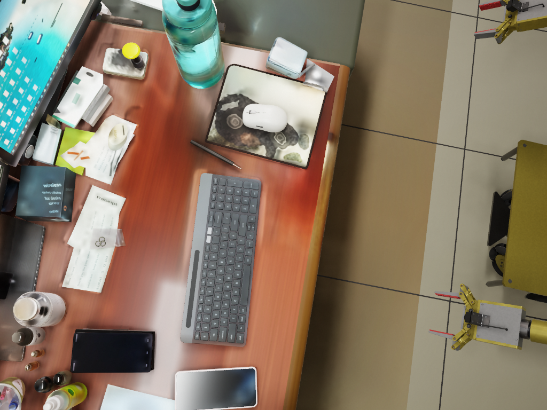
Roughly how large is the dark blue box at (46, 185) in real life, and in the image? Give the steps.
True size ≈ 11.7 cm
Endpoints: (43, 221), (48, 166)
Apparent size = √((48 − 43)² + (221 − 166)²) = 55 px
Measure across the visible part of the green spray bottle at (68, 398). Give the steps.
True size ≈ 4.0 cm
Endpoints: (63, 387), (72, 407)
Apparent size = √((72 − 63)² + (407 − 387)²) = 22 px
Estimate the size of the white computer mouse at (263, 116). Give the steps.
True size ≈ 10.3 cm
Endpoints: (243, 112), (287, 121)
Apparent size = √((287 − 243)² + (121 − 112)²) = 45 px
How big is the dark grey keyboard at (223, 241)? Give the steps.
True size ≈ 36.1 cm
Endpoints: (212, 344), (231, 176)
Apparent size = √((231 − 212)² + (344 − 176)²) = 169 px
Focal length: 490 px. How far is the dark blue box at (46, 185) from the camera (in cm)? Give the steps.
Depth = focal length × true size / apparent size = 490 × 11.7 / 55 = 104.2 cm
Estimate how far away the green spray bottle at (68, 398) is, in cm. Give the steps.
Depth = focal length × true size / apparent size = 490 × 4.0 / 22 = 89.1 cm
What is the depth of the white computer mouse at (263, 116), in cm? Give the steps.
Depth = focal length × true size / apparent size = 490 × 10.3 / 45 = 112.2 cm
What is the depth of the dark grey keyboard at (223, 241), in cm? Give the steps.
Depth = focal length × true size / apparent size = 490 × 36.1 / 169 = 104.7 cm
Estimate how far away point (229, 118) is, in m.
1.140
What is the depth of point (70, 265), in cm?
104.5
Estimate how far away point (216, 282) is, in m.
1.042
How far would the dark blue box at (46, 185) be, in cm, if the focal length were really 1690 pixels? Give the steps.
Depth = focal length × true size / apparent size = 1690 × 11.7 / 55 = 359.5 cm
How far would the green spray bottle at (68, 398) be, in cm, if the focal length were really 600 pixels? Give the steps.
Depth = focal length × true size / apparent size = 600 × 4.0 / 22 = 109.1 cm
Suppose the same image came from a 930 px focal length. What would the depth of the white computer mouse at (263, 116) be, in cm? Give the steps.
Depth = focal length × true size / apparent size = 930 × 10.3 / 45 = 212.9 cm
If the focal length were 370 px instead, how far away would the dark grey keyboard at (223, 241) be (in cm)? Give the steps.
Depth = focal length × true size / apparent size = 370 × 36.1 / 169 = 79.0 cm
